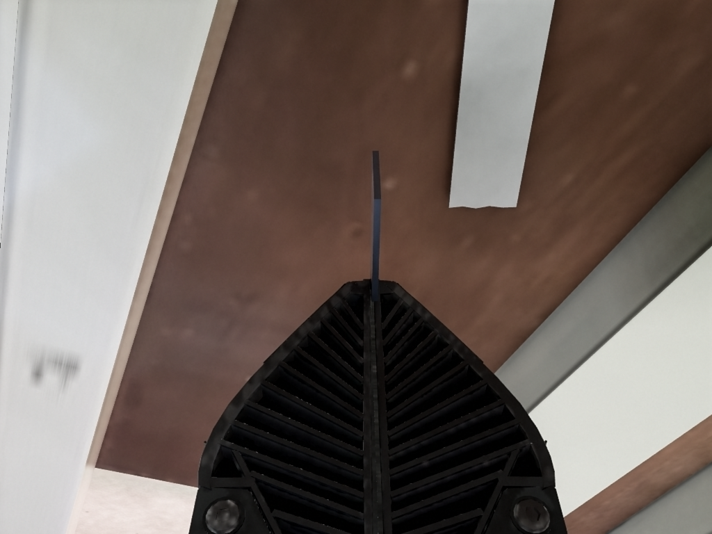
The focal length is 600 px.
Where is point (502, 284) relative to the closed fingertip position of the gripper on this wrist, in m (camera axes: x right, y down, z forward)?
(0.032, -0.008, 0.023)

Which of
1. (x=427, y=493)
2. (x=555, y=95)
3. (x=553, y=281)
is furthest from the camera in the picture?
(x=553, y=281)

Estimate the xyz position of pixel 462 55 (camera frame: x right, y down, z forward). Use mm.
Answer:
(19, -37, 105)

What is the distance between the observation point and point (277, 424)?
0.296ft

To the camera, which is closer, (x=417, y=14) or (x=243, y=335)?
(x=417, y=14)

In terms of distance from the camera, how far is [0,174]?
0.077 m

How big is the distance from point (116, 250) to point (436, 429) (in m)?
0.052

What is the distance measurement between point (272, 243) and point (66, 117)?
68mm

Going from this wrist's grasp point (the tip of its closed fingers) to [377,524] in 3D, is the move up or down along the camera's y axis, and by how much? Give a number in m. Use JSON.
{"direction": "down", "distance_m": 0.022}

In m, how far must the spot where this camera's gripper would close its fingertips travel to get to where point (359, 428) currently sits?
0.032

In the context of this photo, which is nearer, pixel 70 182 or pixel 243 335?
pixel 70 182

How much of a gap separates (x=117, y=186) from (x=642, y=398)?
12.4 centimetres

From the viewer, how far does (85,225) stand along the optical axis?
82mm

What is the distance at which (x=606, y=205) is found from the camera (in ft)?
0.421

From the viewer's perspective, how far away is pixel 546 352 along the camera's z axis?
0.147m

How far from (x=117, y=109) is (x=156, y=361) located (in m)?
0.106

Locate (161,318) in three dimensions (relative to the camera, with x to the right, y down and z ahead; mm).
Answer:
(-49, 13, 152)

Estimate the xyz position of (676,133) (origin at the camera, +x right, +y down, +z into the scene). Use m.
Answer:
(0.062, -0.026, 0.117)

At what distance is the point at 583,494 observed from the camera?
0.561 feet

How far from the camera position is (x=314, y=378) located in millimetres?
99

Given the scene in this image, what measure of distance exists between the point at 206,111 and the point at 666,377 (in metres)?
0.115

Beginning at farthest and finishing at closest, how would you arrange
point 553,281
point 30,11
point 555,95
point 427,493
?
point 553,281
point 555,95
point 427,493
point 30,11

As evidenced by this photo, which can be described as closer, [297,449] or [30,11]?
[30,11]

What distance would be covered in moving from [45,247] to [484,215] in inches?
3.36

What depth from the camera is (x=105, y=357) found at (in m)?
0.100

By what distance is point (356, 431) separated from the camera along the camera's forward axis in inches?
3.45

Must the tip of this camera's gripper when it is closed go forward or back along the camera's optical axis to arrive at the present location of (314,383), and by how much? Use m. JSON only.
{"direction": "back", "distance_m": 0.026}
